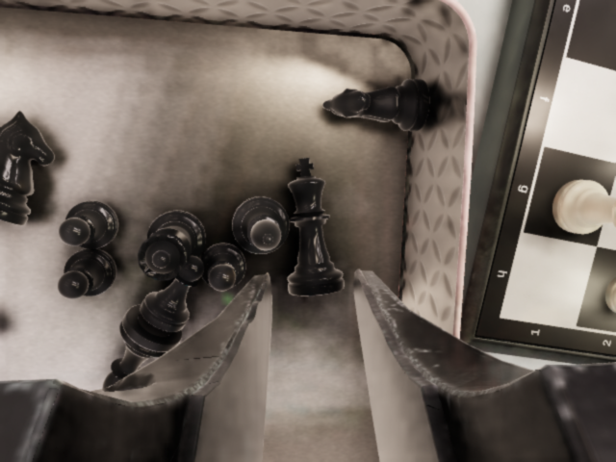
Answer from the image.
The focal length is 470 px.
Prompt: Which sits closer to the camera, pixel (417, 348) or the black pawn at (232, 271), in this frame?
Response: pixel (417, 348)

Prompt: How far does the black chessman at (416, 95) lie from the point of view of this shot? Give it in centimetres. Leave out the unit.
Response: 15.2

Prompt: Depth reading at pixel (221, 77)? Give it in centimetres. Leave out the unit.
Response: 15.8

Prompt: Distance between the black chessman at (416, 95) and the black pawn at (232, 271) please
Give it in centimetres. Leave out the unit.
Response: 8.2

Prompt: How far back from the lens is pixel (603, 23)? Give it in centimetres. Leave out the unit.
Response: 16.6

